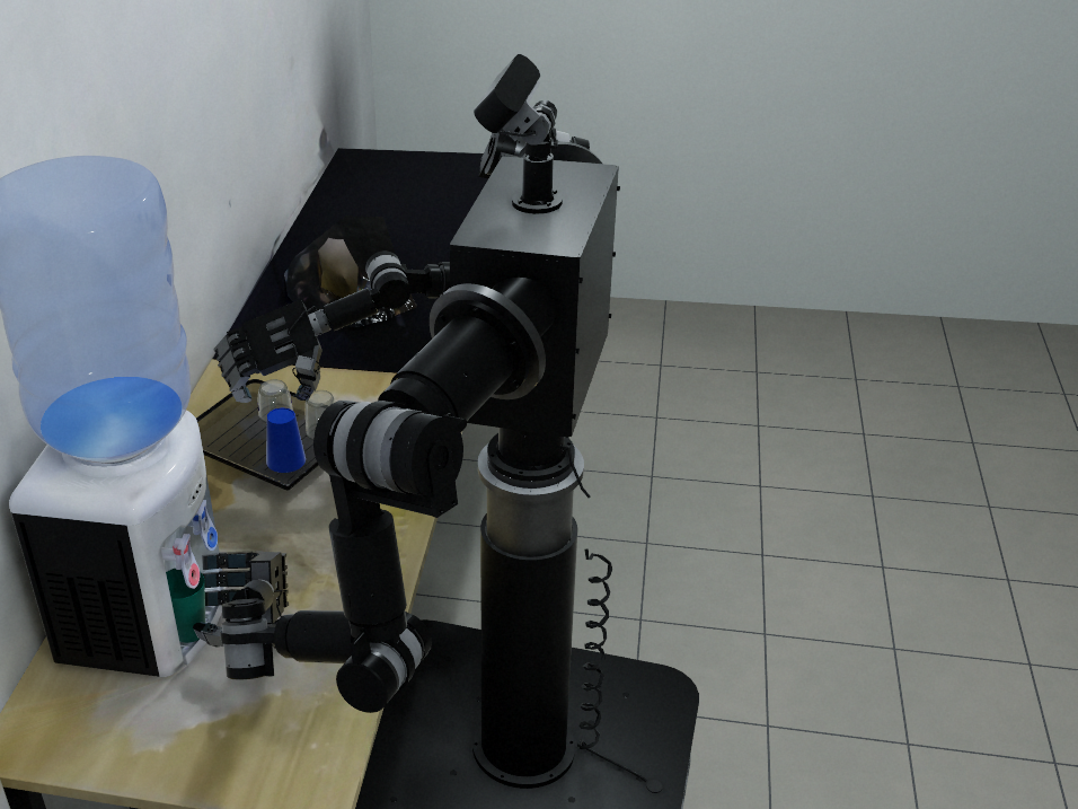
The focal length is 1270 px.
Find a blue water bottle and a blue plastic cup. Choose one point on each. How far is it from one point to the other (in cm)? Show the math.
Blue water bottle: pixel (59, 270), depth ≈ 169.5 cm
Blue plastic cup: pixel (282, 456), depth ≈ 251.2 cm
Difference in the image plane ≈ 35.5 cm
Depth difference = 251.2 − 169.5 = 81.7 cm
Straight-line distance = √(difference in the image plane² + depth difference²) = √(35.5² + 81.7²) = 89.1 cm
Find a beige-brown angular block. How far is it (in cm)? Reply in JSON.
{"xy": [346, 275], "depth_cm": 297.5}
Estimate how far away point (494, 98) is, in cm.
157.8
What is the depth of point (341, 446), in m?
1.48
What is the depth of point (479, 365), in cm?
153.7
